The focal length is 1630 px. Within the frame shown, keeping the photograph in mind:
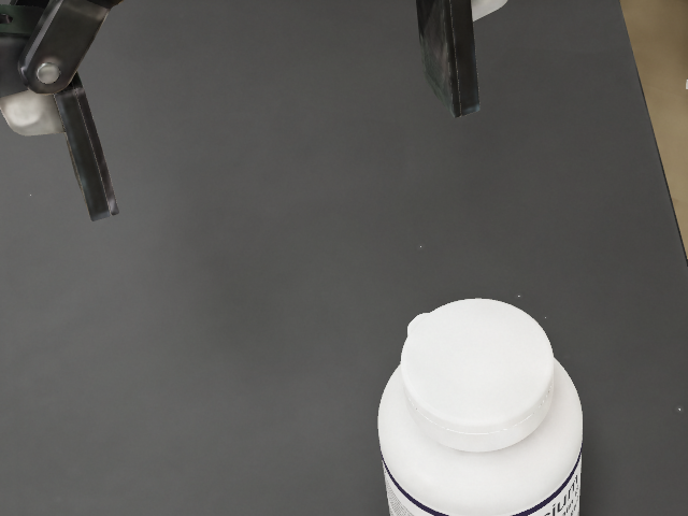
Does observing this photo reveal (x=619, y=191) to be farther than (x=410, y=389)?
Yes

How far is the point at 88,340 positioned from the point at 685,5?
1208mm

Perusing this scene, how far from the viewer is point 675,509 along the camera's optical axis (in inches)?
19.76

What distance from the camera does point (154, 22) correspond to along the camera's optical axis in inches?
25.68

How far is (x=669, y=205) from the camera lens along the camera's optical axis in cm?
57.3

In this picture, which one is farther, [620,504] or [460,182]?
[460,182]

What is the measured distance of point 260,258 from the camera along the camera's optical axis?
0.575 meters

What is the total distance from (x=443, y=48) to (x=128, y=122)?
253 millimetres

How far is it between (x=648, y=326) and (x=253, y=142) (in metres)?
0.164

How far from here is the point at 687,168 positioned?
60.03 inches

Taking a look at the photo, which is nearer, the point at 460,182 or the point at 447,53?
the point at 447,53

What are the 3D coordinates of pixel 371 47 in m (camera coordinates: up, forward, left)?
(0.082, 0.633, -0.011)

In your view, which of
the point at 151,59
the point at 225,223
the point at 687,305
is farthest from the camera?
the point at 151,59

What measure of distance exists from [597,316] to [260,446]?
12.1cm

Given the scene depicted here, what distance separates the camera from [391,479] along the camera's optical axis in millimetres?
446

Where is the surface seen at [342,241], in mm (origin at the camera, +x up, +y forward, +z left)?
(6, 577, 1)

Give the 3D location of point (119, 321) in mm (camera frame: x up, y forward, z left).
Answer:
(-22, 564, 78)

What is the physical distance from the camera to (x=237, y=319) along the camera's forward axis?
1.838 ft

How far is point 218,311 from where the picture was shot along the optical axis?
1.848 ft

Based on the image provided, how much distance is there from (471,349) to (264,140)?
0.207m

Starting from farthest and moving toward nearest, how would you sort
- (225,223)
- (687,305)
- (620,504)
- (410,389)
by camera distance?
(225,223), (687,305), (620,504), (410,389)

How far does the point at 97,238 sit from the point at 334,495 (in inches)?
5.47

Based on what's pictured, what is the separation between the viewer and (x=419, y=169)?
59.3cm
